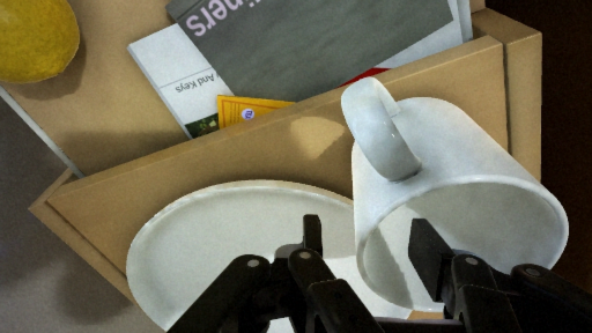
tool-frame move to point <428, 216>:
0.054 meters to the right, 0.017 meters down, 0.056 meters forward
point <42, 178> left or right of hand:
left
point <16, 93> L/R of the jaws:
left
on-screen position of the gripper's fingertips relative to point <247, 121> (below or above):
below
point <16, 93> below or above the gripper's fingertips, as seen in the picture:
above
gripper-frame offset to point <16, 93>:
0.258 meters to the left, 0.061 meters up, 0.113 meters forward
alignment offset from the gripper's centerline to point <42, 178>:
0.348 meters to the left, 0.048 meters down
